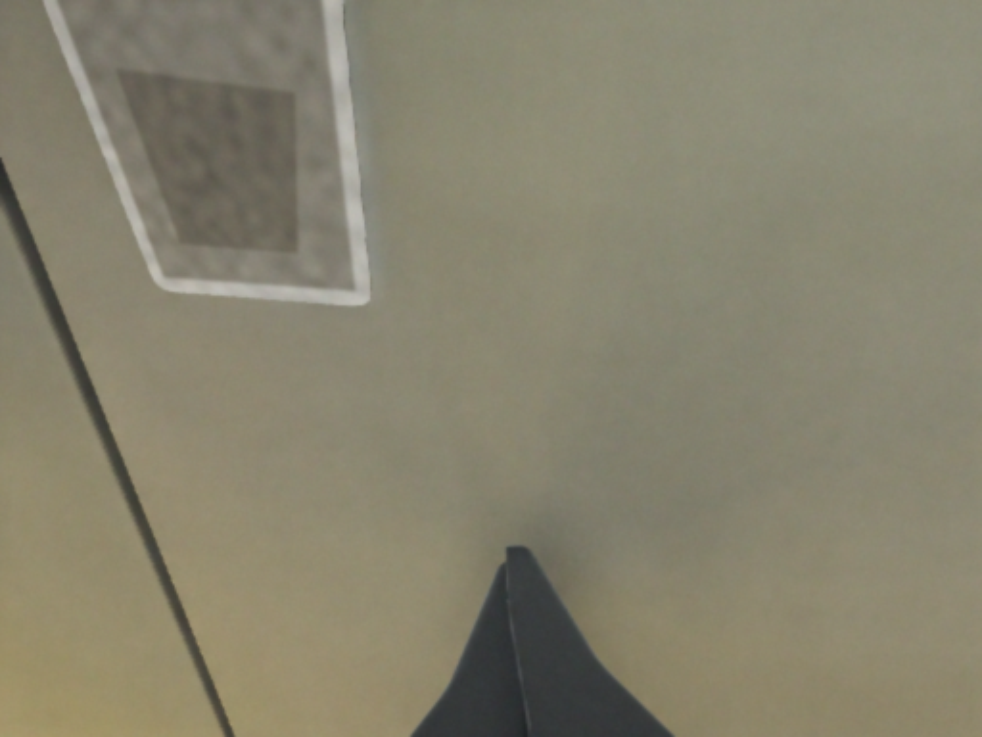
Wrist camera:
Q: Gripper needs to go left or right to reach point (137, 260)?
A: Left, judging by the image.
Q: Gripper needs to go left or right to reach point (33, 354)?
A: Left, judging by the image.
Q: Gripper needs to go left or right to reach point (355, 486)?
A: Left, judging by the image.
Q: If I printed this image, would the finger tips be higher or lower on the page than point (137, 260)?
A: The finger tips are lower in the image.
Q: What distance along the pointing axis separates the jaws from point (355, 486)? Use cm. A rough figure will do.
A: Looks like 1 cm.
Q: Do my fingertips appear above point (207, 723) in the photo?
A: Yes.
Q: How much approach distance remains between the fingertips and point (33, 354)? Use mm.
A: About 24 mm.
